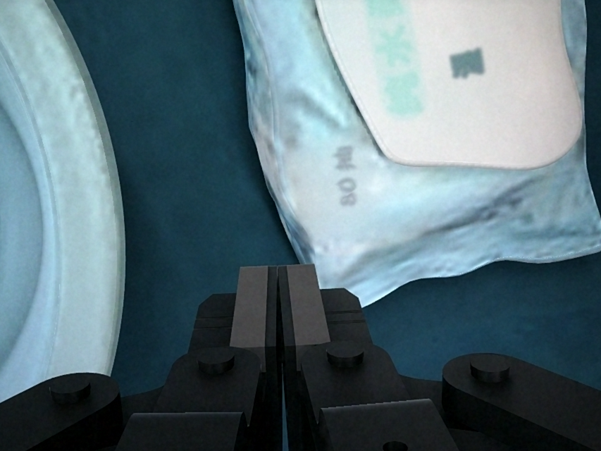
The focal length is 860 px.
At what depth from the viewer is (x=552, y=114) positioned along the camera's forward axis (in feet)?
0.862

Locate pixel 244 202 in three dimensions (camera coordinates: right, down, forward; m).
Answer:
(-0.020, -0.008, 0.310)

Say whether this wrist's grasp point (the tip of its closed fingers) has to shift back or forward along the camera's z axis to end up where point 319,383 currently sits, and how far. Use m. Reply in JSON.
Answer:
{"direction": "back", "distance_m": 0.045}

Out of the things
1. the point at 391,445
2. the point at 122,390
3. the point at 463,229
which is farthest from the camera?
the point at 122,390

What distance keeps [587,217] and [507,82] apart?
0.204 feet

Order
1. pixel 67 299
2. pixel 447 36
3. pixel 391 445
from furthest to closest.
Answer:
1. pixel 447 36
2. pixel 67 299
3. pixel 391 445

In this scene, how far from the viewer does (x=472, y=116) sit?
26.1cm

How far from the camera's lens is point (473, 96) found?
0.855ft

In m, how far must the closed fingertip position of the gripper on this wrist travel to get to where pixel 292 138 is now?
0.120

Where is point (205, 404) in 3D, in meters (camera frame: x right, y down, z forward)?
(-0.012, 0.022, 0.104)

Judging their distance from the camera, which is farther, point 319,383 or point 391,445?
point 319,383

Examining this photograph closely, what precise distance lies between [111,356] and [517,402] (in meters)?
0.143

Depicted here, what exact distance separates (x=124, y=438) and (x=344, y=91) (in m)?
0.189

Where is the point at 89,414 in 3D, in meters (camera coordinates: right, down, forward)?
(-0.025, 0.023, 0.103)

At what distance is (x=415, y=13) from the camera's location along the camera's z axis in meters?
0.257

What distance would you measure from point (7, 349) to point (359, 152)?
0.470ft

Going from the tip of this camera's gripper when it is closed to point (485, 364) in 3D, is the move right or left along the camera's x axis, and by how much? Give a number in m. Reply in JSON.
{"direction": "right", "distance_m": 0.027}

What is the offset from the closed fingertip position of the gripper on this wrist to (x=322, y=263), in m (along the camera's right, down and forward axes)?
(0.011, -0.006, 0.127)

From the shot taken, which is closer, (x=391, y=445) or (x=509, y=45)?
(x=391, y=445)

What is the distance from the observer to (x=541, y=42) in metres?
0.261

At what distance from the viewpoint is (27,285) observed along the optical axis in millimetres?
301

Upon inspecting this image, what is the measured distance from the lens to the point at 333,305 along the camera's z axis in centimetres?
14.5

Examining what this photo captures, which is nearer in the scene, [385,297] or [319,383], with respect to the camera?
[319,383]

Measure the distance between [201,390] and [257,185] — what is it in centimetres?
20.6

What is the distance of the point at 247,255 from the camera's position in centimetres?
31.1

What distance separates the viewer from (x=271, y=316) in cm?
13.1

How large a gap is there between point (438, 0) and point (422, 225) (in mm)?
71
